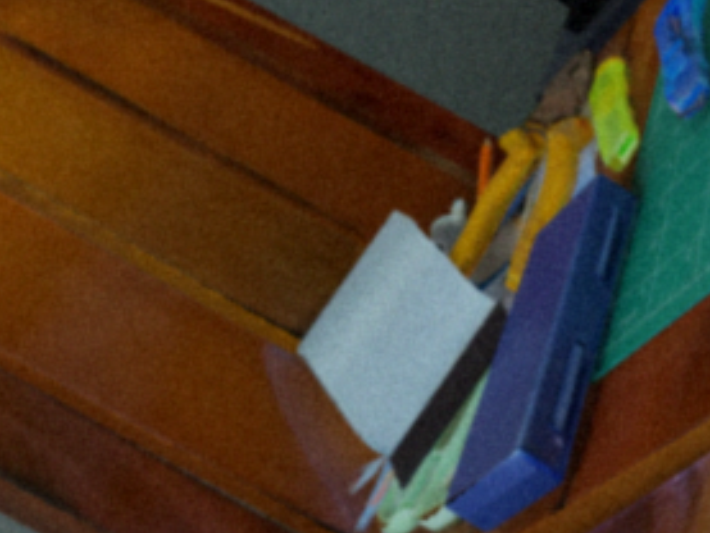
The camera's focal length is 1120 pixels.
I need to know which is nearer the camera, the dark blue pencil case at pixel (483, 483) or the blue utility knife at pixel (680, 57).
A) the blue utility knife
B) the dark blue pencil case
B

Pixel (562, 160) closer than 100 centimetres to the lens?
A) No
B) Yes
B

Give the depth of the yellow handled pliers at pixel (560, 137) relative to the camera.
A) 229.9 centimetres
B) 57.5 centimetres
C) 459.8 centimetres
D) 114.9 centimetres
B

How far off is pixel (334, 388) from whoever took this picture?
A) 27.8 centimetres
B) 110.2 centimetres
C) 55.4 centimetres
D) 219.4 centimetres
C

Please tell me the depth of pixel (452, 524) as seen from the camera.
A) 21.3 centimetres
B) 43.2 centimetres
B

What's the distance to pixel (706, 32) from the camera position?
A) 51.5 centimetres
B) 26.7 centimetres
A

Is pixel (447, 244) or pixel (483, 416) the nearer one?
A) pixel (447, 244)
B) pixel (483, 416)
B

